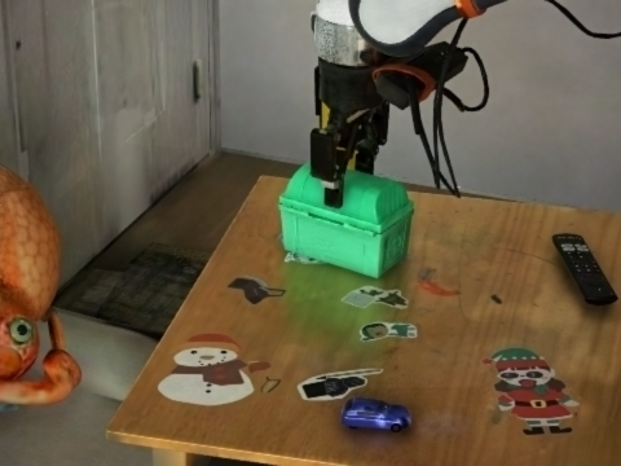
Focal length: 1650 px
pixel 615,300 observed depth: 1.8 metres
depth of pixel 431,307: 1.8 metres
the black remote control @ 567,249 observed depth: 1.9 metres
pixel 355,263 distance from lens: 1.9 metres
